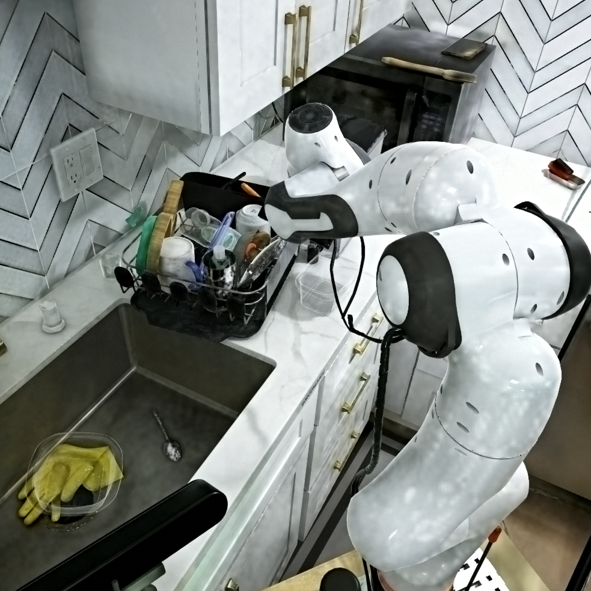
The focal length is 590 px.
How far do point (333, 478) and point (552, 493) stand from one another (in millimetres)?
806

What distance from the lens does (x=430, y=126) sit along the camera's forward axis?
1.661m

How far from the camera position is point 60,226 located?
1.293 m

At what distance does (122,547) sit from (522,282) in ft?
1.338

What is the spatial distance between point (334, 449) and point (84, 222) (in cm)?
91.4

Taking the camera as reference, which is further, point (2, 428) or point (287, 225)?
point (2, 428)

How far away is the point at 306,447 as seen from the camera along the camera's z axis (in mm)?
1401

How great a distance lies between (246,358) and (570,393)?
1.036 metres

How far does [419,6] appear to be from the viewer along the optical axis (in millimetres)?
1926

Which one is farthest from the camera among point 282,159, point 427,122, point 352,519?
point 282,159

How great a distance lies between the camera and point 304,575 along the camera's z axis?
1066 mm

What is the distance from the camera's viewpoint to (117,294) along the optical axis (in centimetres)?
133.4

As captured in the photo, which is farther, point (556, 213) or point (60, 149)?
point (556, 213)

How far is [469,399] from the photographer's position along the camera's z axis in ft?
1.841

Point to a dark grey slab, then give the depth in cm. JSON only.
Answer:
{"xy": [459, 48], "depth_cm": 175.6}

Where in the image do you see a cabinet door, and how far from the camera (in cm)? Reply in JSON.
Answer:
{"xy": [246, 38], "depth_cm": 111.3}

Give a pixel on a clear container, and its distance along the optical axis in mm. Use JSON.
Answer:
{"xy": [62, 470], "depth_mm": 1223}

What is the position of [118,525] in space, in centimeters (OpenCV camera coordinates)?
(-35.2, 45.6, 116.6)

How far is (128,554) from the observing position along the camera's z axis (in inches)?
17.29

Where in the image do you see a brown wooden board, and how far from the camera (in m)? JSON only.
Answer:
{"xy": [165, 223], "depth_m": 1.193}

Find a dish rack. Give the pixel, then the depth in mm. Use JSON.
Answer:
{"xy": [151, 285], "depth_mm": 1188}

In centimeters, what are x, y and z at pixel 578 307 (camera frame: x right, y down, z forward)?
(74.4, 3.2, 154.6)
